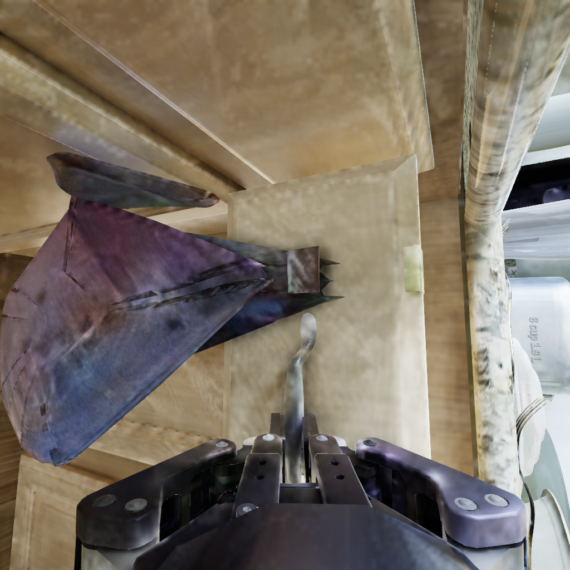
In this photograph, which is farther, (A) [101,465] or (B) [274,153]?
(A) [101,465]

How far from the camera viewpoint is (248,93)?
174mm

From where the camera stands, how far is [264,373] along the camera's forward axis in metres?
0.21

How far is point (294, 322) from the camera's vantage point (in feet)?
0.68

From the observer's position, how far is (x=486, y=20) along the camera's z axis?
110 millimetres

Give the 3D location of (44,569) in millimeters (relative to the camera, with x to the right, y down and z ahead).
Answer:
(-416, 491, 578)

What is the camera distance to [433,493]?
0.359ft

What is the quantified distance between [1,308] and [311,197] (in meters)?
0.81

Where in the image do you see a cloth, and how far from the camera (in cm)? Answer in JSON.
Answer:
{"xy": [86, 371], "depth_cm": 22.5}

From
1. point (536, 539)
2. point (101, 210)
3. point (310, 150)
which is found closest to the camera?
point (310, 150)

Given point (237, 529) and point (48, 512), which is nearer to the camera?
point (237, 529)

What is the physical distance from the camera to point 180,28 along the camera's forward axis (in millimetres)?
135

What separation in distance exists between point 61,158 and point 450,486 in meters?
0.26

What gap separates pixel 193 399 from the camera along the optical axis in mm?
470

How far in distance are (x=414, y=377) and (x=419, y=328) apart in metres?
0.03

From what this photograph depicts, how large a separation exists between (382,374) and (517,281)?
0.52m

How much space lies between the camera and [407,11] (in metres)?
0.14

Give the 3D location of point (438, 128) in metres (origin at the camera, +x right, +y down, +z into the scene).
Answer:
(0.105, -0.107, 0.229)
